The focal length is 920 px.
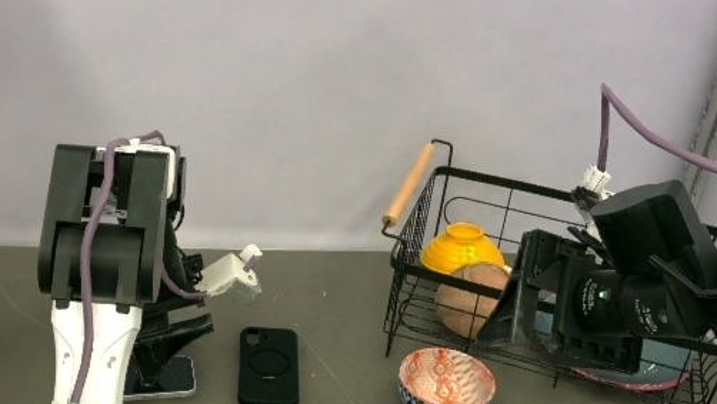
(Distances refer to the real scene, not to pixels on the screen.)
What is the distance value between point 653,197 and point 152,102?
0.806 metres

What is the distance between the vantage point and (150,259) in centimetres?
70.8

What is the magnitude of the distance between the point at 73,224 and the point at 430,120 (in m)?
0.781

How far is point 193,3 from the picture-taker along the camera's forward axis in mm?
1258

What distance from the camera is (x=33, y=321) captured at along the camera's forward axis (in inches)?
46.89

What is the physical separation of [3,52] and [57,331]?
67.6cm

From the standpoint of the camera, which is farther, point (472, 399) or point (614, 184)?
point (614, 184)

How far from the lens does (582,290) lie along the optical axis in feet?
2.648

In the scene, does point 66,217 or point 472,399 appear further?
point 472,399

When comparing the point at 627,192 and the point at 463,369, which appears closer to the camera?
the point at 627,192

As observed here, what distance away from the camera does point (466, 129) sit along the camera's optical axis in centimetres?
142.7

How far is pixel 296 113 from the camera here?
4.475 ft

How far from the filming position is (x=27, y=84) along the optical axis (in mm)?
1270

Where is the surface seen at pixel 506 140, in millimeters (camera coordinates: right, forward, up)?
(228, 1449, 95)

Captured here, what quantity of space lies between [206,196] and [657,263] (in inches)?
32.82

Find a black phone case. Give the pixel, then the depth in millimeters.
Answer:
(269, 371), 1144 millimeters

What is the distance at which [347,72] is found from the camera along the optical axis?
134.7cm

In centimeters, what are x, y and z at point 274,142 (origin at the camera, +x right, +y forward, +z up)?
(-12.6, 138.0, 9.0)

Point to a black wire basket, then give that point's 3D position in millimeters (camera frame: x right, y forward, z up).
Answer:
(396,206), at (48, 1171, -6)
